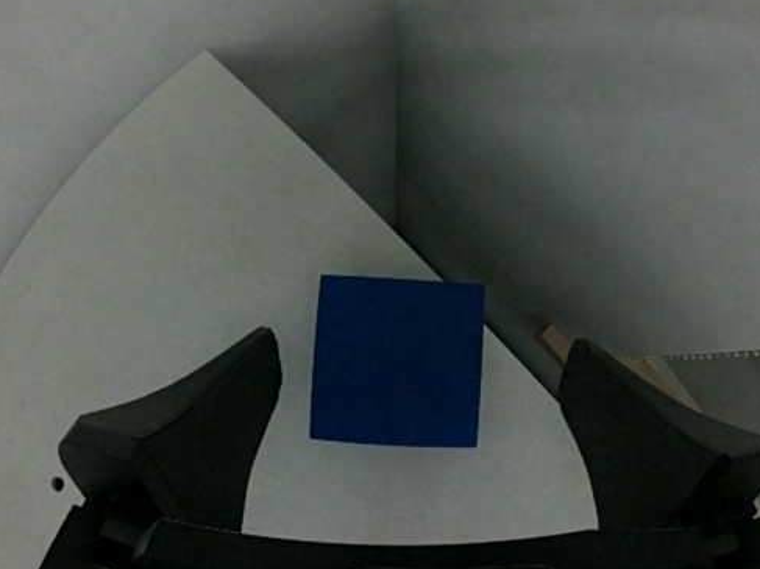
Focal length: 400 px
### How far does the blue cube at (408, 337) lie from the point of view of this shot in inches?
4.6 inches.

### how wide would u say the blue cube at (408, 337) is
(in inches)
2.0 inches.

